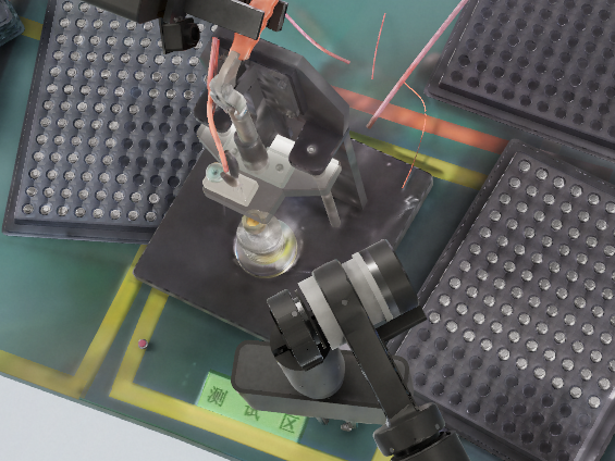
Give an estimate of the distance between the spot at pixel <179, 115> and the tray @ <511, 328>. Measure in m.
0.40
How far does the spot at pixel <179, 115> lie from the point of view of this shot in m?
1.56
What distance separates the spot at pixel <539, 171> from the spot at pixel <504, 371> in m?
0.20
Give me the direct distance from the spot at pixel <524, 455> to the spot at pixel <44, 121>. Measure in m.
0.59
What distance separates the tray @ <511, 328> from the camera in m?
1.42
